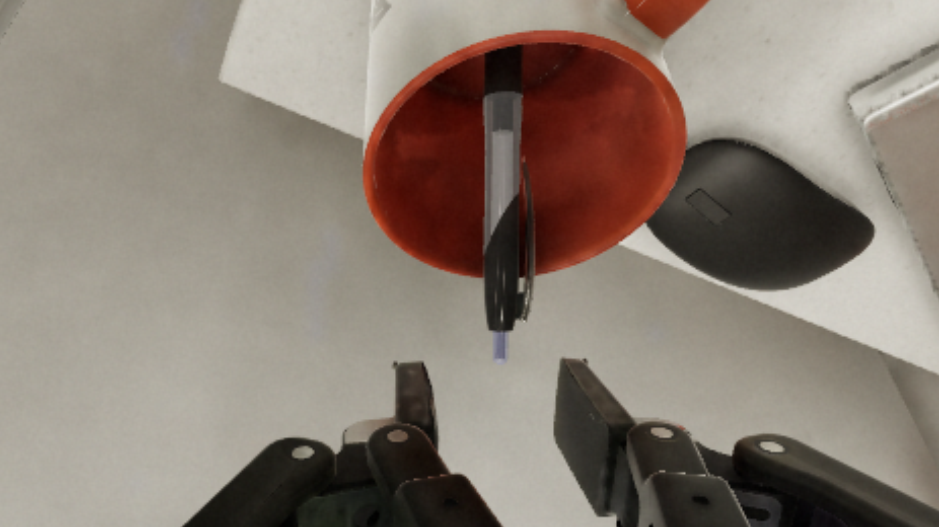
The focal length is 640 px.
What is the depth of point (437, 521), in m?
0.092
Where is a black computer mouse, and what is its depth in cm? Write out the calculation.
Position in the image: (716, 221)
Edge pixels: (728, 285), (796, 162)
Size in the image = √((796 - 728)² + (285 - 162)²) = 141 px
Real size ≈ 6.7 cm
Distance from the camera = focal length × real size / size in the image = 640 × 6.7 / 141 = 30.4 cm
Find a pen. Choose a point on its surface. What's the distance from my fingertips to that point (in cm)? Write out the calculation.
Where the fingertips would meet: at (489, 396), depth ≈ 17.3 cm
Pen: at (497, 230), depth ≈ 18.9 cm
Ahead = object depth - fingertip depth = 18.9 - 17.3 = 1.6 cm
Right of the fingertips ≈ 0.5 cm
Down from the fingertips ≈ -4.7 cm
Straight-line distance = √(ahead² + right² + down²) = √(1.6² + 0.5² + (-4.7)²) = 5.0 cm
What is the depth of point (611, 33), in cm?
13.8
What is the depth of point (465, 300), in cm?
36.0
